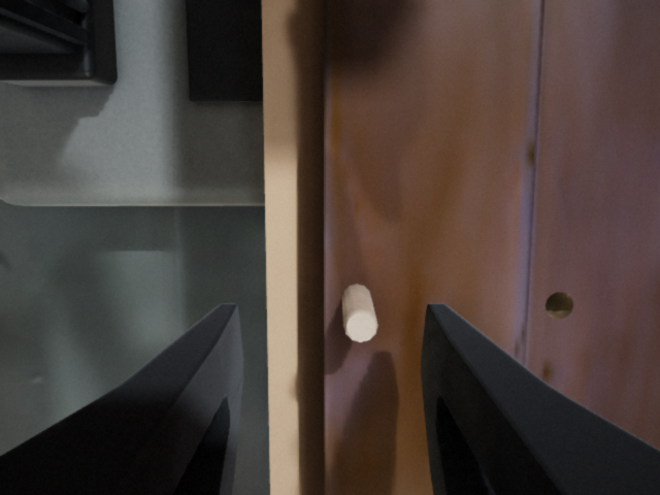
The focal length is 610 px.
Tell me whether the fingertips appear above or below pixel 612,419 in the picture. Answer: above
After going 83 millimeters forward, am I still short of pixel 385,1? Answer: no
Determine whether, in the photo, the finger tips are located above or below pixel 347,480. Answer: above
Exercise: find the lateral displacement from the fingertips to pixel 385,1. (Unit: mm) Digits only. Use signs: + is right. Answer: 10
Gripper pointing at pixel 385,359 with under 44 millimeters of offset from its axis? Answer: yes
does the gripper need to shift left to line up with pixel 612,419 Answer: no
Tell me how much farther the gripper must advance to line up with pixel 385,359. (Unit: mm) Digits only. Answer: 14
